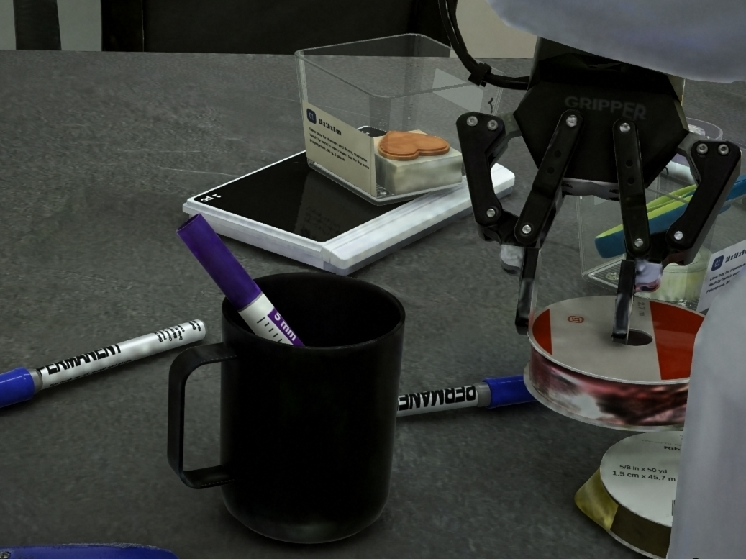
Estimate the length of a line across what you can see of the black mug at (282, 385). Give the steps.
Physical span ≈ 12.3 cm
Endpoints: (269, 537), (293, 272)
Span in pixels = √((293 − 269)² + (537 − 272)²) = 266 px
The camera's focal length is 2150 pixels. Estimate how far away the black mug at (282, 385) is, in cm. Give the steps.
Distance from the camera = focal length × physical span ÷ span in pixels = 2150 × 12.3 ÷ 266 = 99.4 cm
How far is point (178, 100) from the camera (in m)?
1.541
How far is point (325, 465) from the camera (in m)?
0.955
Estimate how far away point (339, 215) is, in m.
1.309
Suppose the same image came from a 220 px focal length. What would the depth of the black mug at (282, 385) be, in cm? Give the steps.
Distance from the camera = focal length × physical span ÷ span in pixels = 220 × 12.3 ÷ 266 = 10.2 cm
